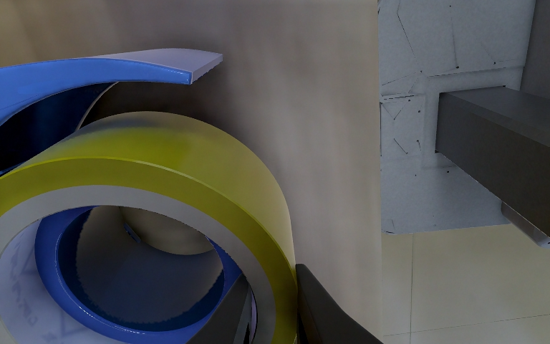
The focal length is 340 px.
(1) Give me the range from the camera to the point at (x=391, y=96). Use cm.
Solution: Close to 64.2 cm.
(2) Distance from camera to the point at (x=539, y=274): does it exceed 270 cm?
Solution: no
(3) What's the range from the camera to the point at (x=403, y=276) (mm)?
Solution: Roughly 1119 mm.
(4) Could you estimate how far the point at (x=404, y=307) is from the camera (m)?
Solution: Maybe 1.171 m.
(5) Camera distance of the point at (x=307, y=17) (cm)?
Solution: Estimated at 12.8 cm.
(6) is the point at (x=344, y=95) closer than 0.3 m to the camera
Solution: yes
